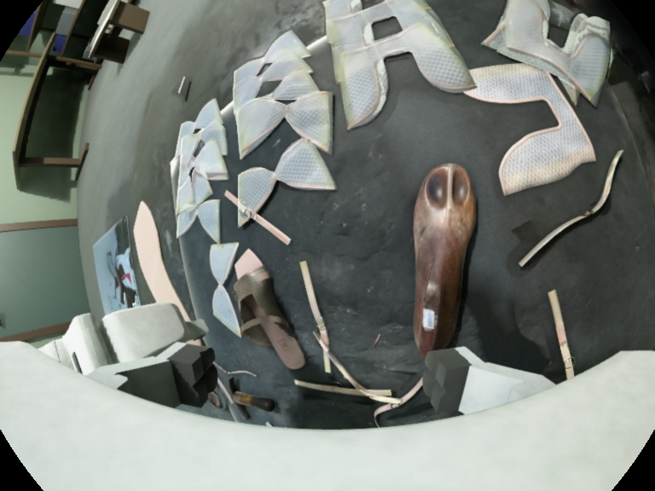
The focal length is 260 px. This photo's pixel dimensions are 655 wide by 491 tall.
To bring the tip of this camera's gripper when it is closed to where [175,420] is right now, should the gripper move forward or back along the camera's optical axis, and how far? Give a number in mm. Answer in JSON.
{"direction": "back", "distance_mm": 54}

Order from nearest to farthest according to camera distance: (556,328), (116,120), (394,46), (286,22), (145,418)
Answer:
(145,418) → (556,328) → (394,46) → (286,22) → (116,120)

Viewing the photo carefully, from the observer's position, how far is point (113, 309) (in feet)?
3.485

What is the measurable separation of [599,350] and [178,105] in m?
1.123

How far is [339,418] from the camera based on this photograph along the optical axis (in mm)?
438

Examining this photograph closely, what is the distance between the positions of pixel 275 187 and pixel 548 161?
1.453ft

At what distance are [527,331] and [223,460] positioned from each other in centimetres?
40.2

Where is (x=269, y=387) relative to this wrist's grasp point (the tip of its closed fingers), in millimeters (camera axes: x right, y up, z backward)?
(-130, -278, -432)

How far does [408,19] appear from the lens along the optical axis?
11.82 inches

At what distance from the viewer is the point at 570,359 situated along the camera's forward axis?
233 mm

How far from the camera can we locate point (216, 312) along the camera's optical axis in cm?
57.1

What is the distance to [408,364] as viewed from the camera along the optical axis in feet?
1.200

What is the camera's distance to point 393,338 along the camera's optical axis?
1.231 ft

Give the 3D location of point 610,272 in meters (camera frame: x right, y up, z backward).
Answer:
(0.402, -0.038, -0.207)

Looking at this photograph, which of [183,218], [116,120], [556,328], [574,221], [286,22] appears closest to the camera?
[574,221]

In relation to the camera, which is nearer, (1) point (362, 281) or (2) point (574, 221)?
(2) point (574, 221)

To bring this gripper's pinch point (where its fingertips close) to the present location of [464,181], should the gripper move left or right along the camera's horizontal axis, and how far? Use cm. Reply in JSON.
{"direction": "right", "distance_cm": 17.9}

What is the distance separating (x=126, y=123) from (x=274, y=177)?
3.423 ft

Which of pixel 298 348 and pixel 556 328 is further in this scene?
pixel 298 348

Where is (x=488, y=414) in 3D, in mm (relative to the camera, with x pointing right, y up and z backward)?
(29, -30, -33)

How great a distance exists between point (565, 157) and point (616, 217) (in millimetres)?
121

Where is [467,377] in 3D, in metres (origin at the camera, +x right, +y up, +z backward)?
(0.044, -0.042, -0.066)

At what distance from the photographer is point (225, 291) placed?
54.3 cm

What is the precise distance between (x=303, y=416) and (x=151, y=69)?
135.1 centimetres

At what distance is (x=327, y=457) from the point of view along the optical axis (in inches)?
1.08

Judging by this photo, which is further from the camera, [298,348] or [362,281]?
[298,348]

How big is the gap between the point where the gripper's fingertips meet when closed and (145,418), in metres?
0.065
